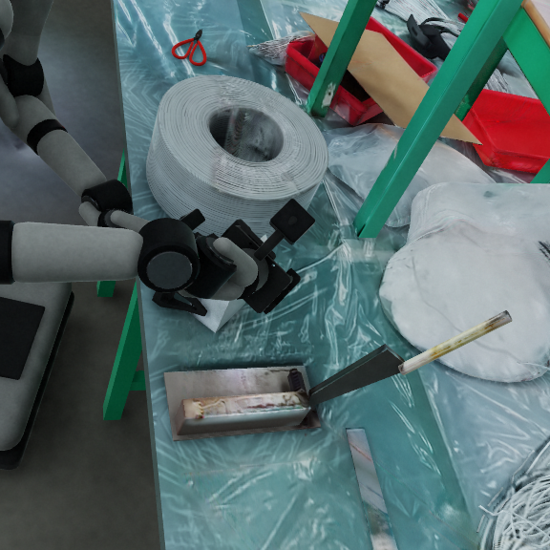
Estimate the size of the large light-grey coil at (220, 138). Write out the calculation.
Physical span ≈ 30.4 cm
Opposite edges: (158, 107), (318, 187)
Span in pixels = sqrt((318 - 158)^2 + (187 - 107)^2) = 179 px
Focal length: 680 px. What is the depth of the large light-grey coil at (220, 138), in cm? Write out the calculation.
Depth = focal length * physical span / span in pixels = 680 * 30.4 / 179 = 115.5 cm
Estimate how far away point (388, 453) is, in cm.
105.5
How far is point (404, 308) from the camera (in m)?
1.230
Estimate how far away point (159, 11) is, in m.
1.567
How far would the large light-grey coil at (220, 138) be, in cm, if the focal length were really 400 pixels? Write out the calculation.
Depth = focal length * physical span / span in pixels = 400 * 30.4 / 179 = 67.9 cm
